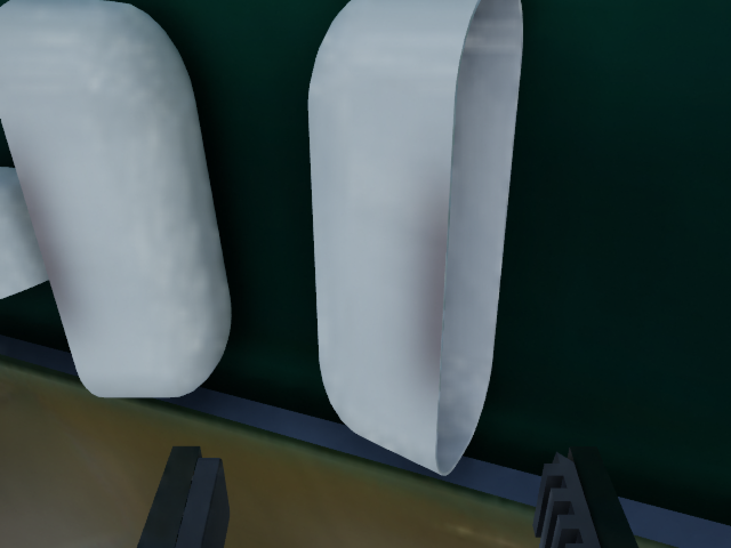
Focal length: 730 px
the point at (58, 491) or the point at (612, 192) nearer to camera
Options: the point at (612, 192) | the point at (58, 491)
Answer: the point at (612, 192)
If I drew a straight line from the point at (681, 270) to the point at (612, 192), how long would it be?
Options: 2.3 cm | 1.1 cm
Answer: 2.3 cm
depth of the point at (596, 290)
Options: 5.7 cm | 3.3 cm | 16.8 cm | 9.8 cm
Answer: 16.8 cm
The point at (681, 270) or the point at (296, 335): which one is farther away from the camera?
Options: the point at (296, 335) | the point at (681, 270)
Answer: the point at (296, 335)
The point at (488, 384) nearer to the lens than the point at (331, 340)?
Options: Yes | No
Answer: No
